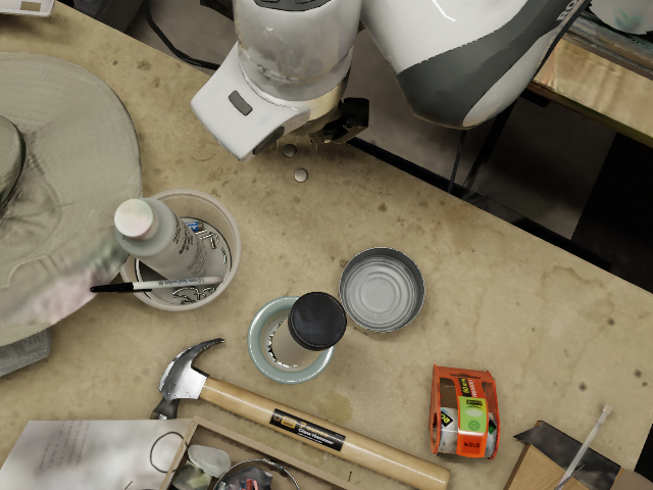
Euclidean the round metal tin at (372, 278)–the spot at pixel (521, 53): 369 millimeters
the white bottle at (184, 255) distance to camera: 742 millimeters
distant one of the spot at pixel (412, 77), the wooden handled hammer at (293, 423): the wooden handled hammer at (293, 423)
line length the spot at pixel (631, 197) to the white bottle at (184, 255): 1382 millimeters
sensor-to-spot at pixel (166, 322) distance: 822 millimeters
camera range to the white ballpoint pen at (128, 287): 747 millimeters
